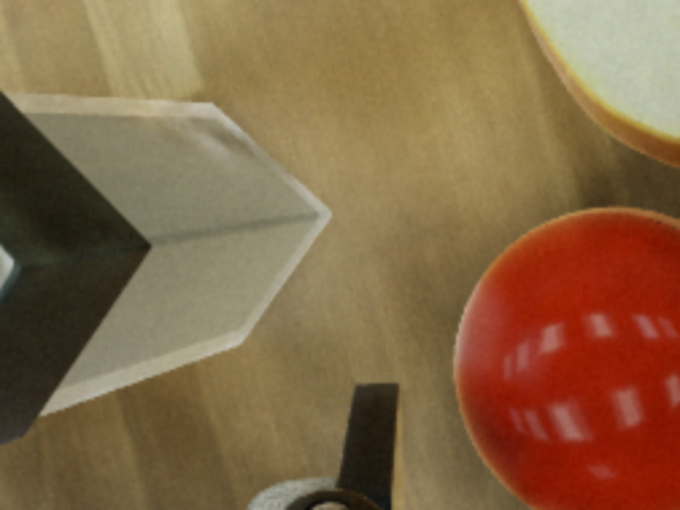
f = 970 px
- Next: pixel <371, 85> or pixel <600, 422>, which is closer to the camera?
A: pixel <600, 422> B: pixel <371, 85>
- A
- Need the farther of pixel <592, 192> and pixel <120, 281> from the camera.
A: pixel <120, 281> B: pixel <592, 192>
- B
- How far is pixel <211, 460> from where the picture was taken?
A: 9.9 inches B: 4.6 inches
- A
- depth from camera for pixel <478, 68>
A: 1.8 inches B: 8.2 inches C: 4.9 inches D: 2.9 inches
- B
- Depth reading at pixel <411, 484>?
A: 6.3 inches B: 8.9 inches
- B
